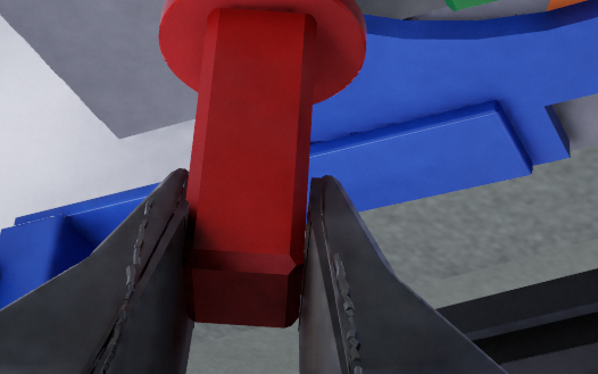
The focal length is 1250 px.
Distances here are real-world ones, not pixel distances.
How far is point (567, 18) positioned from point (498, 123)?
0.026 meters

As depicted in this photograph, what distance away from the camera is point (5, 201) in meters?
0.363

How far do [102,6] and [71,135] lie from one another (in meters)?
0.113

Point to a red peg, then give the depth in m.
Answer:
(307,39), 0.146 m

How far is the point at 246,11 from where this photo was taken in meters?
0.147

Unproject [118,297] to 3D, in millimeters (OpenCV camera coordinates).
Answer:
(-15, 9, 101)

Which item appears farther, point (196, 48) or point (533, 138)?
point (533, 138)

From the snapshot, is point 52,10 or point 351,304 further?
point 52,10

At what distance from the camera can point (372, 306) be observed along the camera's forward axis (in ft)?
0.335

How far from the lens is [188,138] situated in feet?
1.088

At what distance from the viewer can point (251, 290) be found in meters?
0.132

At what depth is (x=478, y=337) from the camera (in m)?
0.403

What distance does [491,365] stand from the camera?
9.1 cm

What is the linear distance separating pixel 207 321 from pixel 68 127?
202 mm

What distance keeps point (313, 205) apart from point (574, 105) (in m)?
0.124

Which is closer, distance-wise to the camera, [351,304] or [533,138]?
[351,304]

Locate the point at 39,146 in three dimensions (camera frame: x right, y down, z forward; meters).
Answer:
(-0.071, -0.011, 0.339)

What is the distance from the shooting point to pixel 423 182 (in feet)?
0.835
